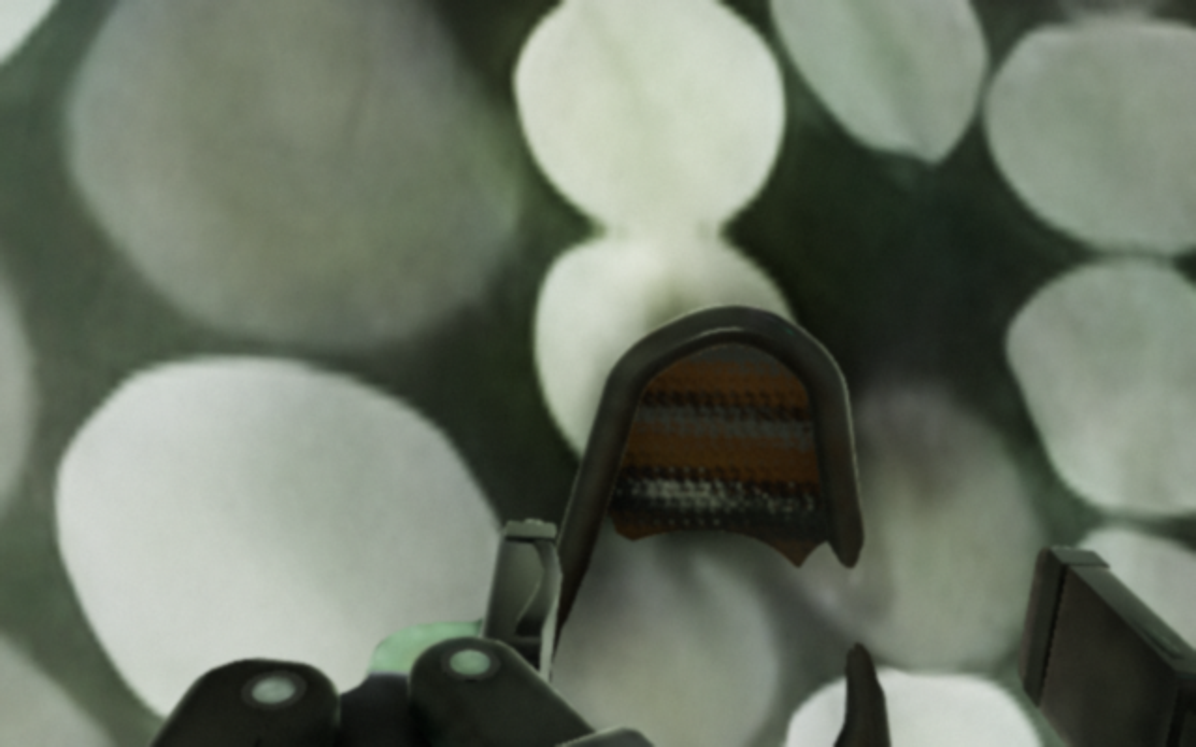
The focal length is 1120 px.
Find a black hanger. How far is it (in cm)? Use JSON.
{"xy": [780, 422], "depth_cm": 19.8}
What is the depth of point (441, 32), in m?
0.219
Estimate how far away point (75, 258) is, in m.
0.201
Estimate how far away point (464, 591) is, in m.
0.209
